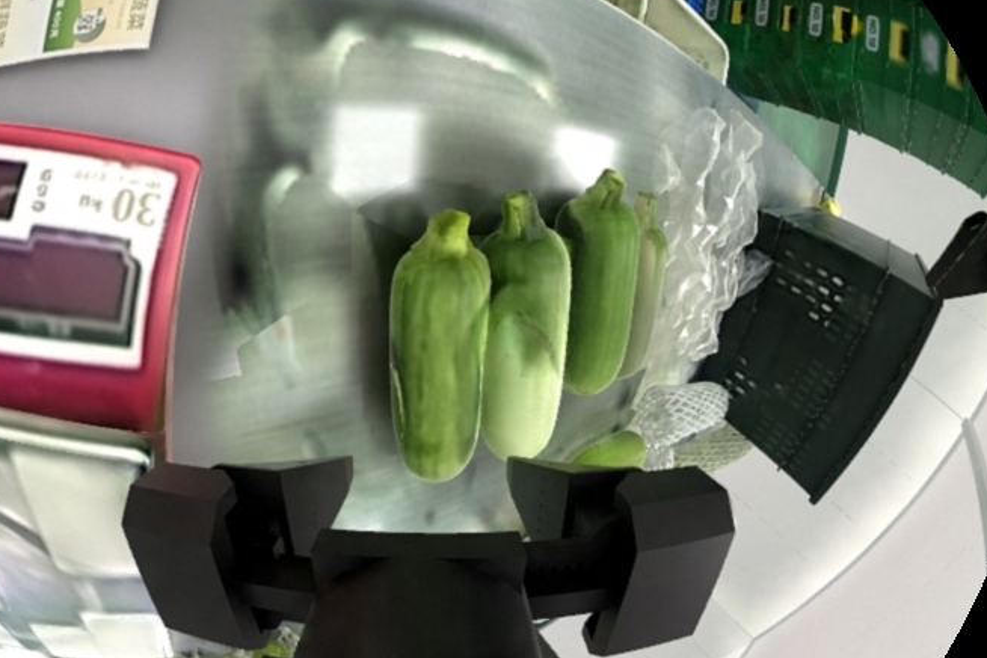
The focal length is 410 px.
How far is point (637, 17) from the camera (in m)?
0.783
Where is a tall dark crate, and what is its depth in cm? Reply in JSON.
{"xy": [859, 301], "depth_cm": 36.6}
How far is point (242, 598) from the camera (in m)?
0.095
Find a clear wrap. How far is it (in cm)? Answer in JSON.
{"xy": [726, 181], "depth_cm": 38.0}
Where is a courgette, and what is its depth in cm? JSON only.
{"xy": [424, 334], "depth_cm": 22.7}
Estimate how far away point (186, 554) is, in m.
0.086
